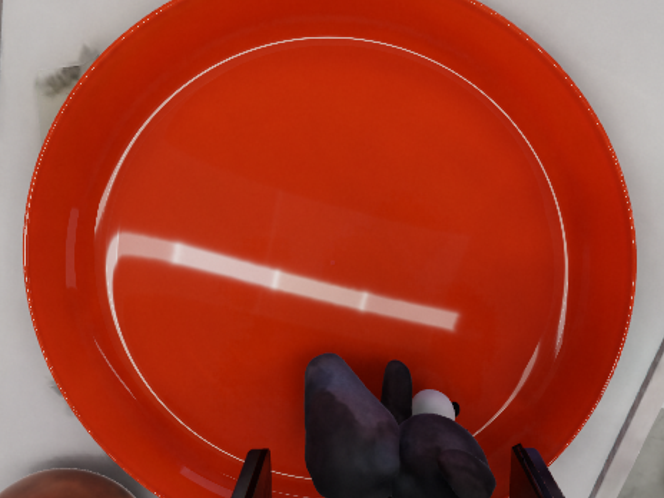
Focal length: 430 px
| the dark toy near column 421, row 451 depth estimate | 0.119 metres |
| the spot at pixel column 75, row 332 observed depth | 0.146 metres |
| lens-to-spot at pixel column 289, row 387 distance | 0.154 metres |
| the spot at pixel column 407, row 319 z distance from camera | 0.146 metres |
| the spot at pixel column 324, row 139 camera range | 0.135 metres |
